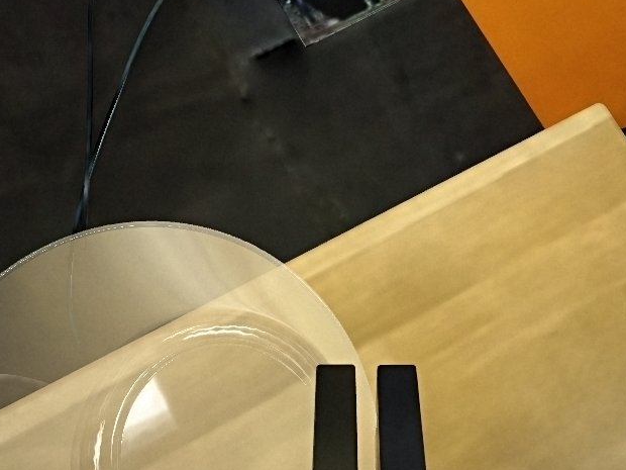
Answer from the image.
Looking through the camera, the point at [59, 206] is about 1047 millimetres away.
Relative to the camera, the point at [451, 430] sits at a depth of 244 millimetres.
Between the point at [438, 241] and the point at [174, 121], the one that comes first in depth is the point at [438, 241].
How much farther the point at [266, 162] is than the point at [377, 443] from the camera: 911 millimetres.
Taking depth into account, the point at [377, 443] and the point at [174, 121] are 967 millimetres apart.
